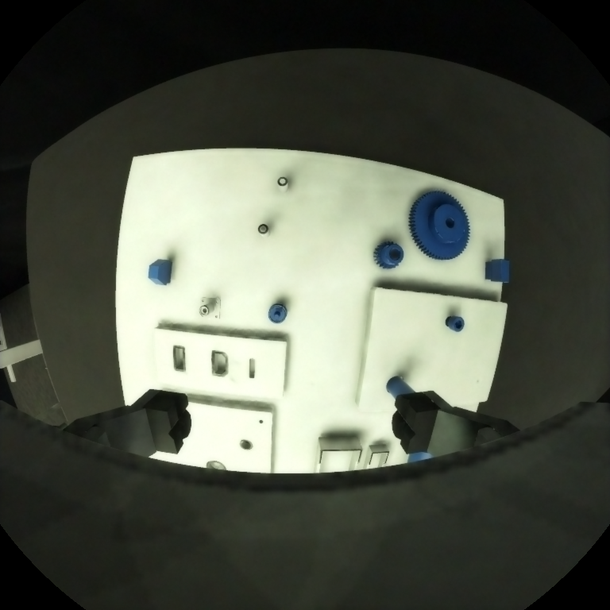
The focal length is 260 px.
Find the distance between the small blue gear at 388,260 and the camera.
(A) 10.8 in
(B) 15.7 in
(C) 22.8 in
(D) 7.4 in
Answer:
(D)
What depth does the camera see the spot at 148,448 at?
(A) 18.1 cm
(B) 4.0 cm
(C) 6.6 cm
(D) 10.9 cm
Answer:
(C)
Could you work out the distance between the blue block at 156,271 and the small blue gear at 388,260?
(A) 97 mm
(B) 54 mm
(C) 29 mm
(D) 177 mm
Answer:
(D)
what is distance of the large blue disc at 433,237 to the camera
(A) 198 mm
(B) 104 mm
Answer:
(A)
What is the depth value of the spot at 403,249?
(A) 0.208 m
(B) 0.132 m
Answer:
(A)
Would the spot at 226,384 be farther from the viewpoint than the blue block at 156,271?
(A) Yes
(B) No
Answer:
(A)
